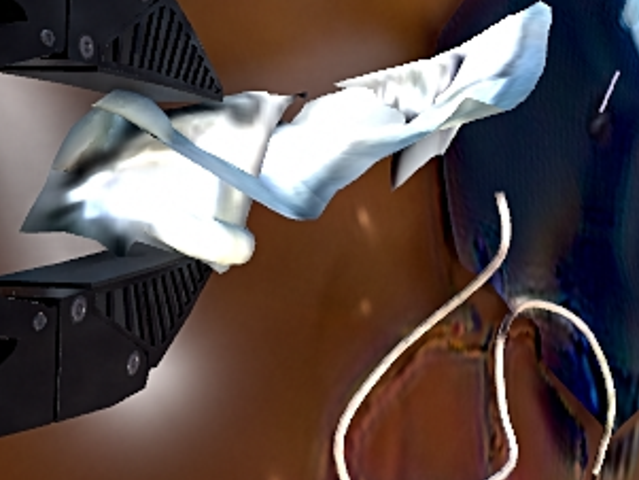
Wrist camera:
Pixel x=232, y=277 is how far from the white cloth at x=141, y=162? Answer in a sentence.
Answer:
The white cloth at x=141, y=162 and pixel x=232, y=277 are 4.4 inches apart.
Compare the depth of the white cloth at x=141, y=162 and pixel x=357, y=355. Which is farther? Answer in a sentence.
Answer:
Between the white cloth at x=141, y=162 and pixel x=357, y=355, the object deeper in the scene is pixel x=357, y=355.
How far is pixel x=330, y=385 from where the picture was taken? Answer in a sentence.
Answer:
The z-distance from the camera to pixel x=330, y=385 is 13.5 inches.
From where this photo was taken, how far away is pixel x=578, y=251? Answer in a sentence.
Answer:
The distance between the lens and pixel x=578, y=251 is 16.2 inches.
